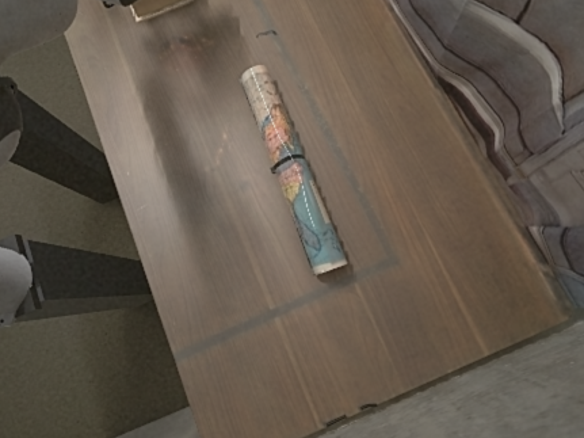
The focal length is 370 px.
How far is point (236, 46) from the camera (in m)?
0.883
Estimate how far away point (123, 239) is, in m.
1.700
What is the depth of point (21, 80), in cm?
191.9
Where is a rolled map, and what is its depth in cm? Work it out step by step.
Position in the image: (327, 243)
Opposite edges: (249, 68), (330, 269)
Size in pixels = √((330 - 249)² + (269 - 68)²) = 217 px
Physical size ≈ 45.2 cm
Depth = focal length × physical size / size in pixels = 370 × 45.2 / 217 = 77.1 cm
